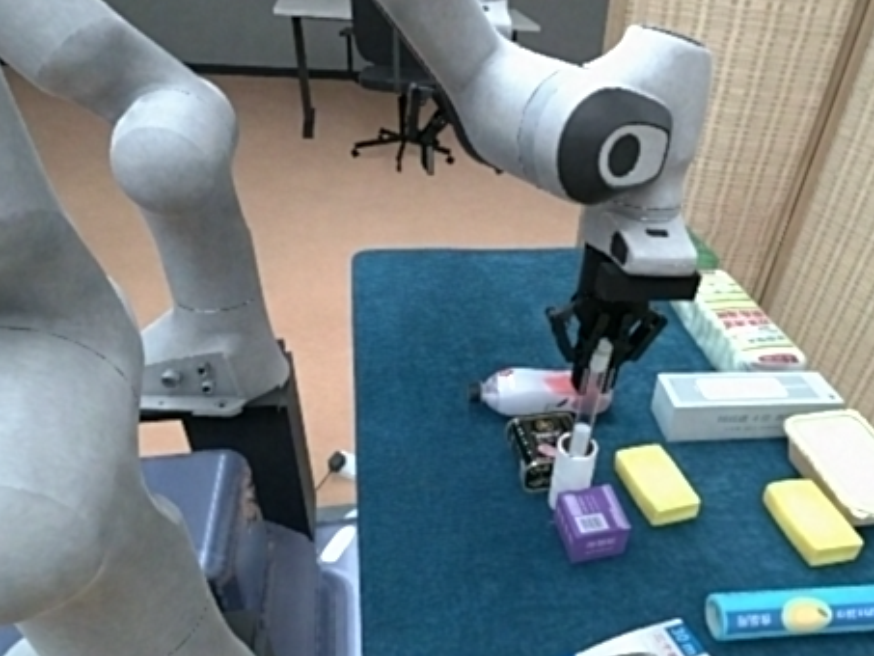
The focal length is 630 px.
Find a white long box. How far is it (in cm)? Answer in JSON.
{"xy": [749, 404], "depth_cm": 89.5}
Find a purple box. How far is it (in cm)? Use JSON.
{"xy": [577, 516], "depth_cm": 72.6}
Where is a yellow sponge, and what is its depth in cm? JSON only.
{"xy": [792, 512], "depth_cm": 77.6}
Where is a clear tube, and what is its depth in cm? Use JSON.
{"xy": [585, 417], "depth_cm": 71.6}
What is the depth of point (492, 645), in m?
0.639
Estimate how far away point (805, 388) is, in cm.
93.9
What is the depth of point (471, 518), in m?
0.769
